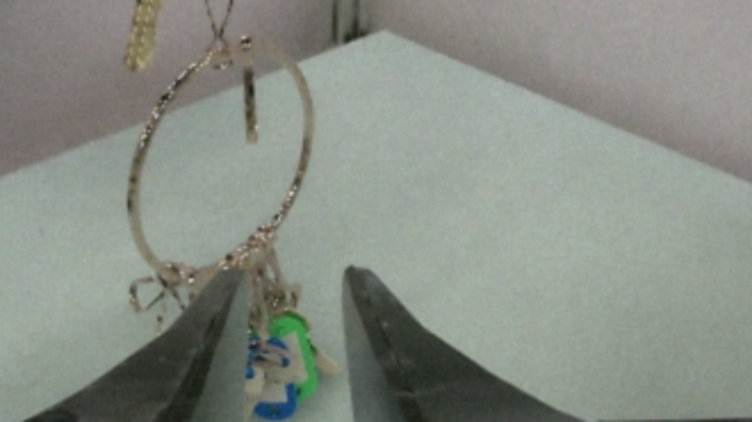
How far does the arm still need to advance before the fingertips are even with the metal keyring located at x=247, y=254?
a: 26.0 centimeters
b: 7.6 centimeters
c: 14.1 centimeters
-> b
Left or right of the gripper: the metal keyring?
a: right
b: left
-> b
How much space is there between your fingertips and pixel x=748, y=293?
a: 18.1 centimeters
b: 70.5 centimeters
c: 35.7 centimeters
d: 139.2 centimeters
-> c
